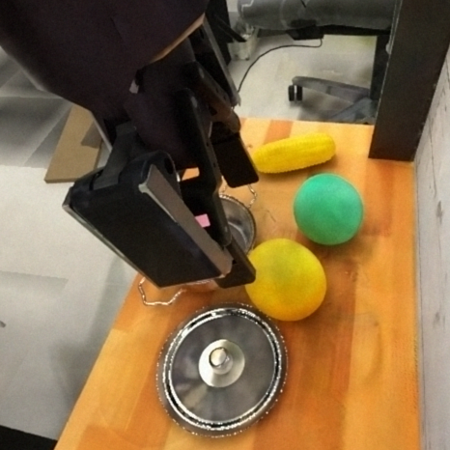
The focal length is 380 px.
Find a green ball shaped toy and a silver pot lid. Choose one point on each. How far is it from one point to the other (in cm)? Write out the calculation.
Green ball shaped toy: pixel (323, 215), depth ≈ 31.6 cm
Silver pot lid: pixel (225, 348), depth ≈ 29.9 cm
Offset in the image plane ≈ 13.0 cm
Depth offset = 31.6 - 29.9 = 1.7 cm
Total distance = √(offset in the image plane² + depth offset²) = √(13.0² + 1.7²) = 13.1 cm
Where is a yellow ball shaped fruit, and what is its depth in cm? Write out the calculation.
Location: (279, 263)
Edge pixels: (285, 239), (285, 320)
Size in pixels = 320 - 239 = 81 px
Actual size ≈ 6.1 cm
Depth = focal length × actual size / size in pixels = 380 × 6.1 / 81 = 28.6 cm
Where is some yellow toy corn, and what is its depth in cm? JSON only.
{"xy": [286, 160], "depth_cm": 39.8}
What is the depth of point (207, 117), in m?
0.19
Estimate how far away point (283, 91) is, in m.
1.51
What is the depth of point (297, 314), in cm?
28.4
